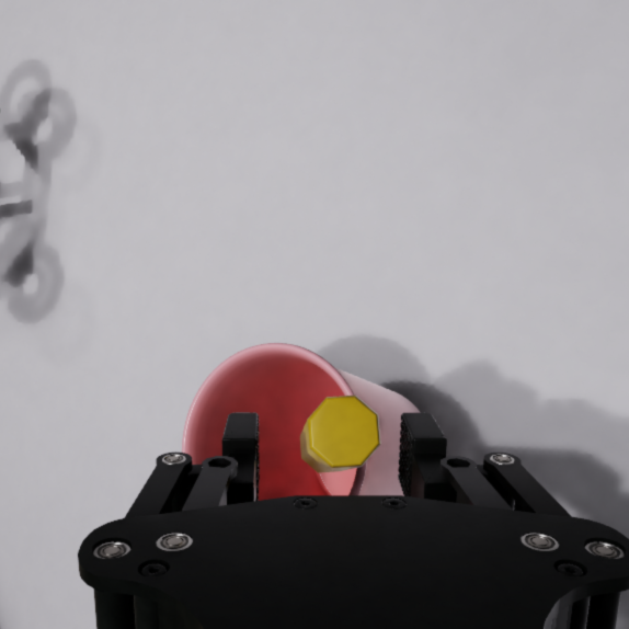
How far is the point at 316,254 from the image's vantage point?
0.347 m

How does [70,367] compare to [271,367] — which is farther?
[70,367]

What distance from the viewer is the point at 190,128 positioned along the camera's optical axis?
0.393 m

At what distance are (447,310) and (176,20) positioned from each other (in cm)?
21.9

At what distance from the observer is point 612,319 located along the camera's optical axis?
0.934ft

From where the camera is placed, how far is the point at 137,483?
14.63 inches

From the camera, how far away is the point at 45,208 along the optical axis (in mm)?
434

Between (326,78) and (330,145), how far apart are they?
3.2 cm

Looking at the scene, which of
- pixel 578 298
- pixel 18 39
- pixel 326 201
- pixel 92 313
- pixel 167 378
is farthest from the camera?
pixel 18 39

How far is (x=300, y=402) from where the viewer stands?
30.7cm

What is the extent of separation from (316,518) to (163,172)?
29.5cm

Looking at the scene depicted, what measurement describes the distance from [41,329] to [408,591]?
34.9 cm

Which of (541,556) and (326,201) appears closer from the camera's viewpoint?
(541,556)

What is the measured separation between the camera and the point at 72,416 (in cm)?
39.9

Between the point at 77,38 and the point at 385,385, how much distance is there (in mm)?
277

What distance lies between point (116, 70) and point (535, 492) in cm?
35.3

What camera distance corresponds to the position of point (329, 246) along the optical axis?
0.344 m

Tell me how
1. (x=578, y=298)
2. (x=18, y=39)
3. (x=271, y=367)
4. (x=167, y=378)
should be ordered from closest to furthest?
(x=271, y=367) → (x=578, y=298) → (x=167, y=378) → (x=18, y=39)

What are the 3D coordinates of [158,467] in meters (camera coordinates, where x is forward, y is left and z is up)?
(0.160, 0.033, -0.032)

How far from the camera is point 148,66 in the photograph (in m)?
0.414

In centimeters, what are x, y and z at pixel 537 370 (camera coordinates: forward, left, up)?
(29.4, -8.3, -2.1)

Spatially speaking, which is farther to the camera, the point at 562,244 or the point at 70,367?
the point at 70,367

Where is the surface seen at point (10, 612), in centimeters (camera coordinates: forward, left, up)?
(39.7, 16.0, -15.7)
